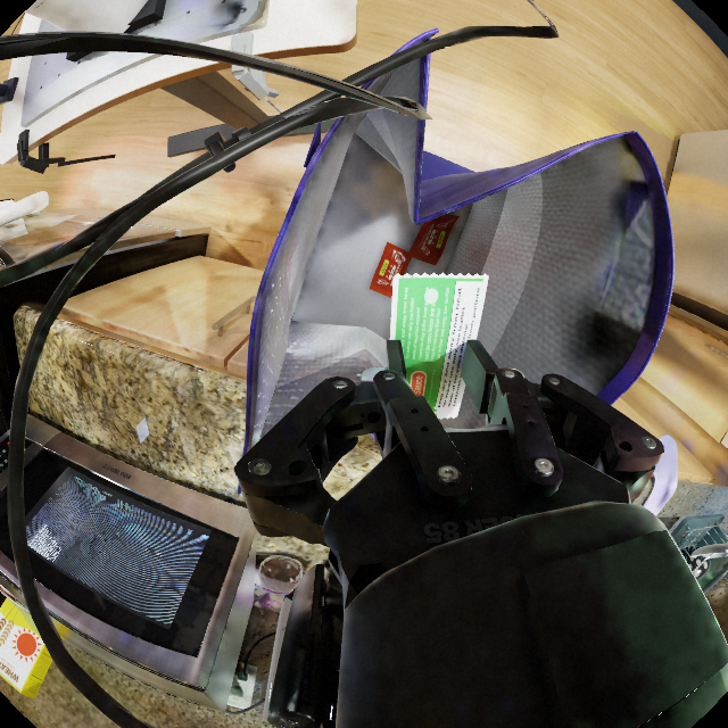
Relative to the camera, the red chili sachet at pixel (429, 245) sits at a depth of 0.483 m.
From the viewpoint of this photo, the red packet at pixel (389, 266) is 0.496 m away.
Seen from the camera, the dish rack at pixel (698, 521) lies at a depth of 0.528 m.
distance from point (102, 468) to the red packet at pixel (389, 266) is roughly 0.537 m
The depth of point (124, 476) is 0.388 m.
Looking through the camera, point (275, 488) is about 0.080 m away.
